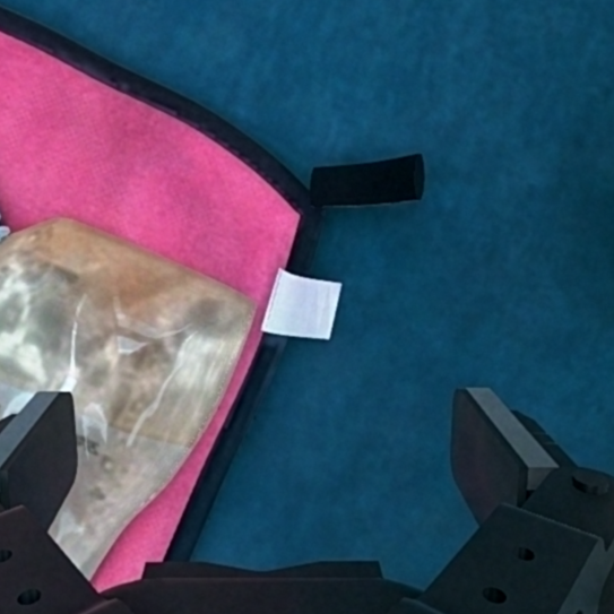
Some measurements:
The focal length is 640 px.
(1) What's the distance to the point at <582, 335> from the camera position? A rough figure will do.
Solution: Approx. 8 in.
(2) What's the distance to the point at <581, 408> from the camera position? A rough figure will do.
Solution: Approx. 9 in.
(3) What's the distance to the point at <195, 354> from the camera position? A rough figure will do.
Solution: Approx. 7 in.
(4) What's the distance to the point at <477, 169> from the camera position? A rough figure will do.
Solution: Approx. 8 in.
